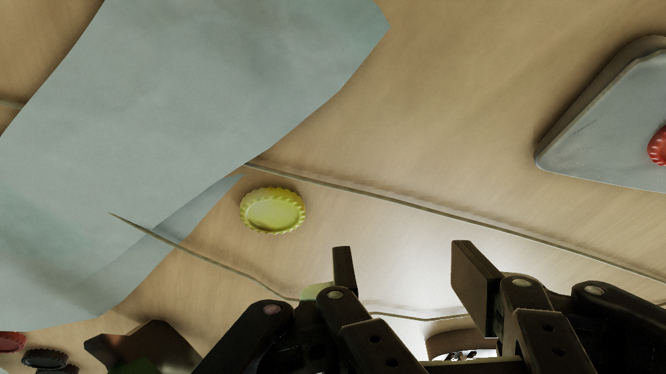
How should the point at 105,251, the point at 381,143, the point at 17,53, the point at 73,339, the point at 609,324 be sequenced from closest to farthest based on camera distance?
the point at 609,324 < the point at 17,53 < the point at 381,143 < the point at 105,251 < the point at 73,339

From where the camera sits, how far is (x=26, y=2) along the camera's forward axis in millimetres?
123

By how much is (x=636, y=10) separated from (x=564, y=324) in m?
0.111

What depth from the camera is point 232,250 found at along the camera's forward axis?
0.232 meters

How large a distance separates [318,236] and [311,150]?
6.6cm

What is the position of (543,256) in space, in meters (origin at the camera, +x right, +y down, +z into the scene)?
(0.133, 0.044, 0.257)

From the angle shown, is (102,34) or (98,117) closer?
(102,34)

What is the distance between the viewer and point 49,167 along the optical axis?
0.168 metres

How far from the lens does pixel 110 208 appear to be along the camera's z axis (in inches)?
7.48

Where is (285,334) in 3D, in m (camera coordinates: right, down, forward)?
(-0.013, 0.041, 0.113)

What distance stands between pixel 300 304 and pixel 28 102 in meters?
0.117

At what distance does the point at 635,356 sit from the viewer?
0.112 metres

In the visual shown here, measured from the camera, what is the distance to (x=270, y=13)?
0.406 ft

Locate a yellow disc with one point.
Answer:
(279, 211)

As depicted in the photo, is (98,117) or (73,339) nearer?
(98,117)

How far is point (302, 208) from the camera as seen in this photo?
19.7 cm

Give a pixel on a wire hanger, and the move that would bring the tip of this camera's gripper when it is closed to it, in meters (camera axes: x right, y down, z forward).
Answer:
[428, 210], offset (0.021, -0.020, 0.037)

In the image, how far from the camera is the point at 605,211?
223 mm

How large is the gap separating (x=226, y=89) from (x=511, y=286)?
11.1cm

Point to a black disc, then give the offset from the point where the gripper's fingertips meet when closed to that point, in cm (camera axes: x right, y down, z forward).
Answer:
[32,360], offset (-26.8, 10.6, 15.5)
